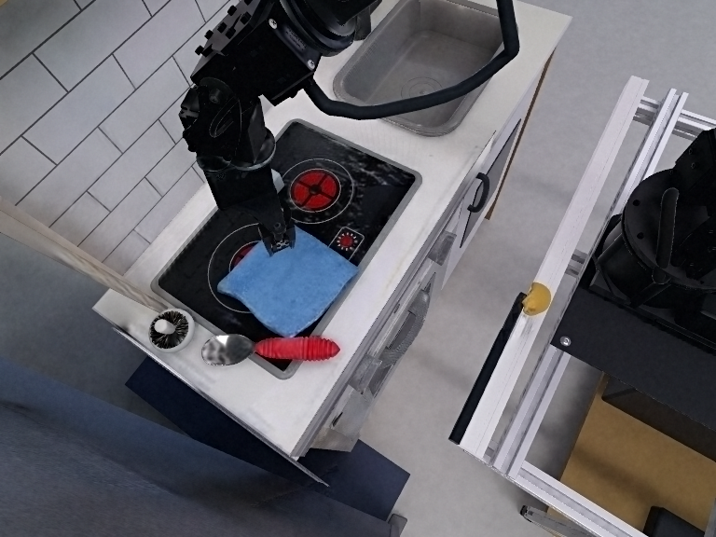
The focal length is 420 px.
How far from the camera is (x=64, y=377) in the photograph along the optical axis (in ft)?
3.264

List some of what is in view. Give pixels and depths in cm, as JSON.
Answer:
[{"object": "blue cloth", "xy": [273, 298], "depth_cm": 44.2}, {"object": "oven door", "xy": [423, 301], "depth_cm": 59.3}, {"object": "metal utensil", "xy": [226, 351], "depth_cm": 43.1}, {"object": "white mushroom", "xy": [164, 336], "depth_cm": 43.0}]

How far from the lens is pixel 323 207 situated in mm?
491

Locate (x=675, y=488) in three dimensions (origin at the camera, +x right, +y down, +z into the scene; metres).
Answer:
(0.544, 0.376, 0.727)

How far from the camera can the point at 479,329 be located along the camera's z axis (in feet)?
3.133

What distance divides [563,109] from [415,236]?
0.967 m

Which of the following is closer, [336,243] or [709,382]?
[709,382]

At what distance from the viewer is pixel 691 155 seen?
0.299 m

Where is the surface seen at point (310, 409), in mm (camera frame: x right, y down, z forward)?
(-45, 135, 405)

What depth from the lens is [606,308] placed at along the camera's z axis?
1.258 feet

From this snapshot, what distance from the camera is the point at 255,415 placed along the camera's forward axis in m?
0.407

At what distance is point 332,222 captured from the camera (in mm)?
482

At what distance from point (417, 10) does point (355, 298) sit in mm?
475

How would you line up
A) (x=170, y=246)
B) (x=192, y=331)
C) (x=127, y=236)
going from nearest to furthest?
(x=192, y=331) < (x=127, y=236) < (x=170, y=246)

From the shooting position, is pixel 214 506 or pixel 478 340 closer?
pixel 214 506

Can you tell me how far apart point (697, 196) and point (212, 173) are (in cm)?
34.2

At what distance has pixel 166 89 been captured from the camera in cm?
41.7

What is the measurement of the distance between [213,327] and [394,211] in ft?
0.764
